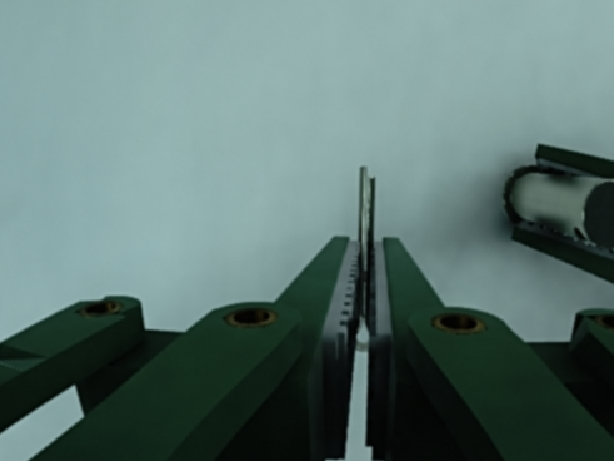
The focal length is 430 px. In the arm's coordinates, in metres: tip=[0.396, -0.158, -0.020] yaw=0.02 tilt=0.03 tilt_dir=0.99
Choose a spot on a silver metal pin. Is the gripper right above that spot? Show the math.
Silver metal pin: at (528, 198)
Where the gripper would land: (365, 245)
Error right in the image ≈ 0.057 m
Error up in the image ≈ 0.023 m
Image right, in the arm's axes = (cos(yaw), sin(yaw)) = (cos(0.02), sin(0.02)) = (1.000, 0.020)
Image up, in the arm's axes = (-sin(yaw), cos(yaw)) = (-0.020, 1.000)
Move = error right · image right + error up · image up = 0.057 · (1.000, 0.020) + 0.023 · (-0.020, 1.000) = (0.057, 0.024) m
Target = tip + move = (0.396, -0.158) + (0.057, 0.024) = (0.453, -0.134) m
Length of the move = √(0.057² + 0.024²) = 0.062 m
Lined up (within 0.02 m)? 0.062 ≥ 0.02, so no
